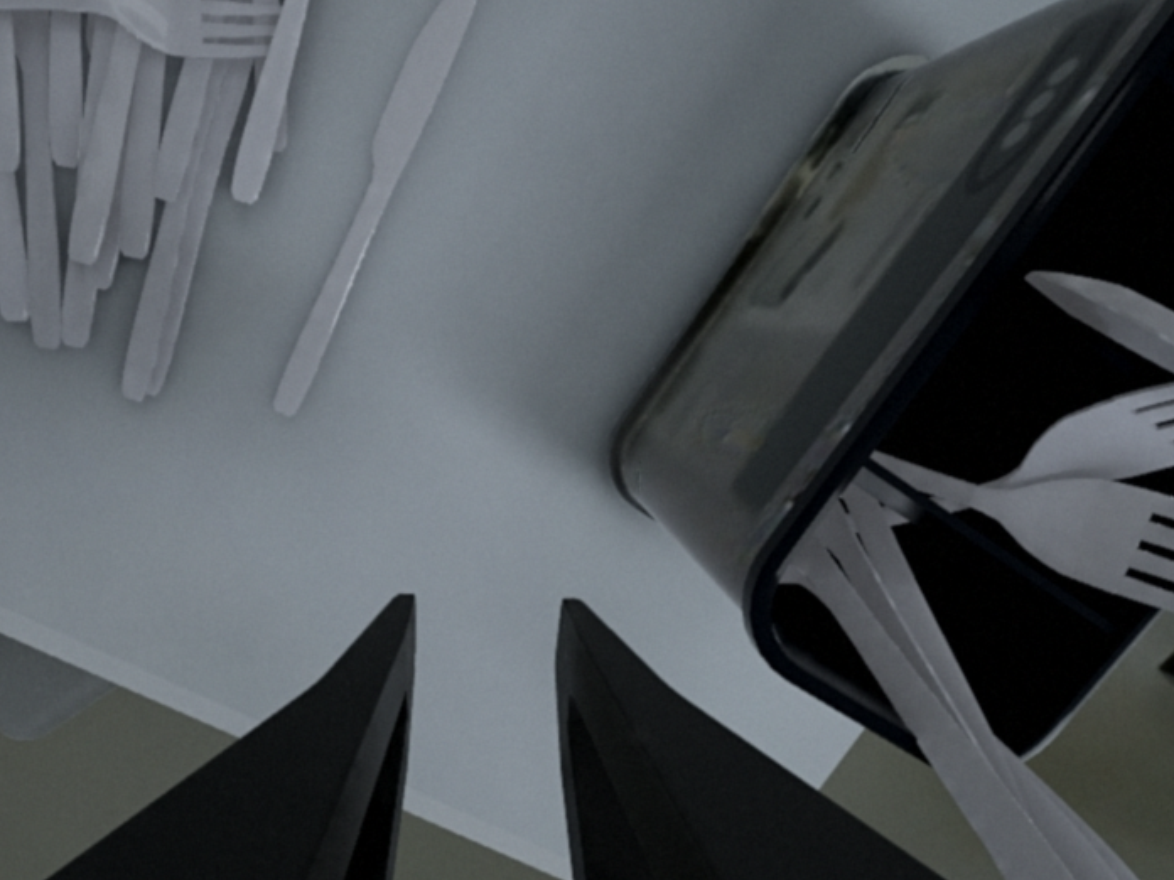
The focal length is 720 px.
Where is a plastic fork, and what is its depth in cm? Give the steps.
Pixel: (1090, 513)
Endpoints: (1087, 583), (1119, 484)
Size in the image = √((1119 − 1087)² + (583 − 484)²) = 104 px
Real size ≈ 2.4 cm
Depth = focal length × real size ÷ size in the image = 720 × 2.4 ÷ 104 = 16.6 cm
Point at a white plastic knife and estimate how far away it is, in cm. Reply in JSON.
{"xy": [432, 59], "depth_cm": 24.2}
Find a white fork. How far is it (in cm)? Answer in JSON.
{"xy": [1098, 447], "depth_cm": 16.2}
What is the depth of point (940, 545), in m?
0.216
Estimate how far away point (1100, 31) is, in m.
0.154
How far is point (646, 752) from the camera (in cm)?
6.5
